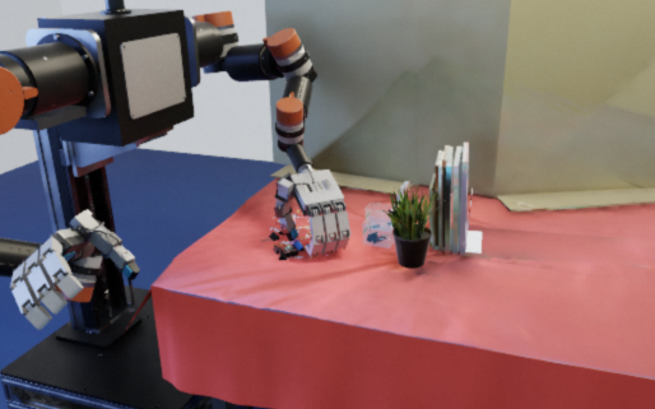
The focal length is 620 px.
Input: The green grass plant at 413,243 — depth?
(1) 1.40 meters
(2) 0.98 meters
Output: (1)
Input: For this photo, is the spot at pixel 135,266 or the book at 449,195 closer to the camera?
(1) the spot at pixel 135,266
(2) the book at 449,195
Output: (1)
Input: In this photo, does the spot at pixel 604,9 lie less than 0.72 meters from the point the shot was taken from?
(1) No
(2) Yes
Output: (1)
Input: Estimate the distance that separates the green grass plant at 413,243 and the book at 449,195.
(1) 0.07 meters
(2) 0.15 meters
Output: (2)
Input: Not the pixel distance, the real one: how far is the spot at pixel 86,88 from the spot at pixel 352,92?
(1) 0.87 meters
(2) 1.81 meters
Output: (1)
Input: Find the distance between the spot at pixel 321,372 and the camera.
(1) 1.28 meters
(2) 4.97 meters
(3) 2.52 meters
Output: (1)
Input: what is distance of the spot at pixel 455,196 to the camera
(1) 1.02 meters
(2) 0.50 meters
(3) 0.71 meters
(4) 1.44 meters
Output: (4)
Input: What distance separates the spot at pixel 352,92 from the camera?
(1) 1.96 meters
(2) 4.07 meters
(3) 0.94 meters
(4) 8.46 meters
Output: (1)
